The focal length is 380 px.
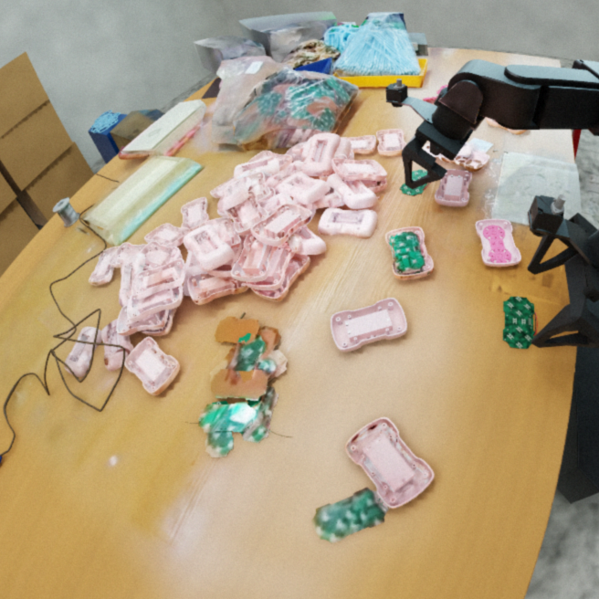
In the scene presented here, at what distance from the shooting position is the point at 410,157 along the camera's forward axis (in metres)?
0.479

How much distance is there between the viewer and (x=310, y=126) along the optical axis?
2.300ft

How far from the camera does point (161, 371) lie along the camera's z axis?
1.590ft

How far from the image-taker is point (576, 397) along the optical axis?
2.424ft

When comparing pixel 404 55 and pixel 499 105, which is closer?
pixel 499 105

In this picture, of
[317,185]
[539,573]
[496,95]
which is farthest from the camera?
[539,573]

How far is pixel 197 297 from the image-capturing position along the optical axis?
1.718ft

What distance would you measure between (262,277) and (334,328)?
0.116m

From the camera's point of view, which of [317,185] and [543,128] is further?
[317,185]

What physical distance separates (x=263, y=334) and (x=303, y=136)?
17.55 inches

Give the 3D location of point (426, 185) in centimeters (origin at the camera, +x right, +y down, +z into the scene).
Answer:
(20.6, -18.6, 58.4)

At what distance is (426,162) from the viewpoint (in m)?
0.470

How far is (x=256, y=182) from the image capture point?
0.644 meters

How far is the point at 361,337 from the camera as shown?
1.457ft

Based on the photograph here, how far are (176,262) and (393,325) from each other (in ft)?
1.076

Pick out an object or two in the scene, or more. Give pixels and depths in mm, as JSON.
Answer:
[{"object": "pale pink bottom housing", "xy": [391, 312], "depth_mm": 458}, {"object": "heaped housing", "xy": [160, 299], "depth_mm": 528}]

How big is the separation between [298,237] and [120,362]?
12.48 inches

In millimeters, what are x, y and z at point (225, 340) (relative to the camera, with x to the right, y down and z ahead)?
(-98, 53, 498)
